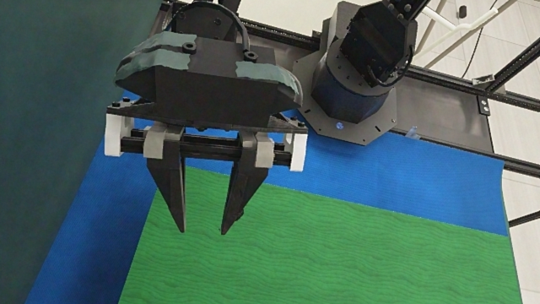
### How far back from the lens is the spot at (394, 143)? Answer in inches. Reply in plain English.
The spot at (394, 143) sits about 24.5 in away.

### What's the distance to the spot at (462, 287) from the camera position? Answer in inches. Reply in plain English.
17.1 in or so.

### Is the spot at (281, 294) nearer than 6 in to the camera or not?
no

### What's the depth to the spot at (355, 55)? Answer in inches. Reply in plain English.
Its depth is about 21.0 in.

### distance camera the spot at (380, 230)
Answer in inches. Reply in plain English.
About 17.6 in.

